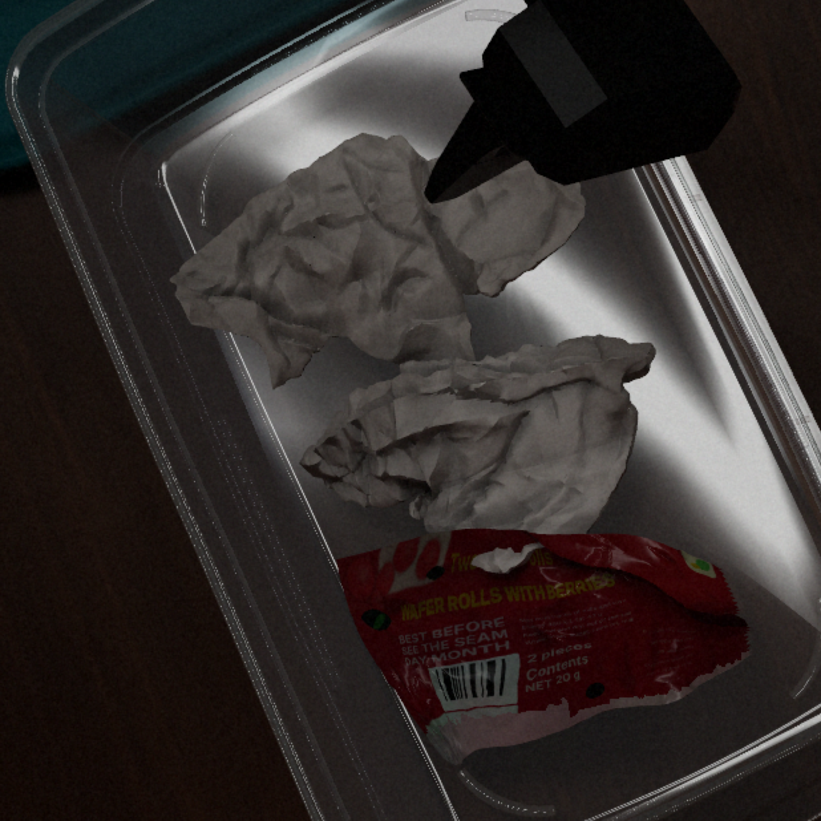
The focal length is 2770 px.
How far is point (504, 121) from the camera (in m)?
0.708
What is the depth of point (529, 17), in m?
0.700
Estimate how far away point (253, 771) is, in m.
0.956
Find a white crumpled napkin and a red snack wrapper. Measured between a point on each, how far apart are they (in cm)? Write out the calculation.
White crumpled napkin: at (505, 435), depth ≈ 91.7 cm
Red snack wrapper: at (614, 642), depth ≈ 89.5 cm
Difference across the image ≈ 7.6 cm
Depth difference = 91.7 - 89.5 = 2.2 cm
Straight-line distance = √(difference across the image² + depth difference²) = √(7.6² + 2.2²) = 7.9 cm
